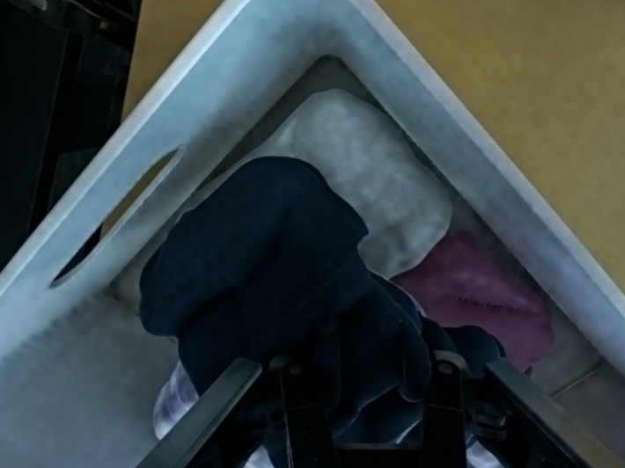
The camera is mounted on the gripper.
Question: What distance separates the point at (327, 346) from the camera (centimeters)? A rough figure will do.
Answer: 14

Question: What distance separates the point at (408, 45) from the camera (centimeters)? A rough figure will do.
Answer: 11

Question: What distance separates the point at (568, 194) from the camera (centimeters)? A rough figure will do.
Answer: 27

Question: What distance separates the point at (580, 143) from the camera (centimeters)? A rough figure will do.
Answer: 26

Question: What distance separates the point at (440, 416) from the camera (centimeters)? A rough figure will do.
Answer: 11

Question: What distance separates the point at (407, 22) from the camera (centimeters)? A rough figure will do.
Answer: 24

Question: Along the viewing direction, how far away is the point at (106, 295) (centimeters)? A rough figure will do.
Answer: 33

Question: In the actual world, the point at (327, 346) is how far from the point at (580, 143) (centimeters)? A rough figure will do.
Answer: 25

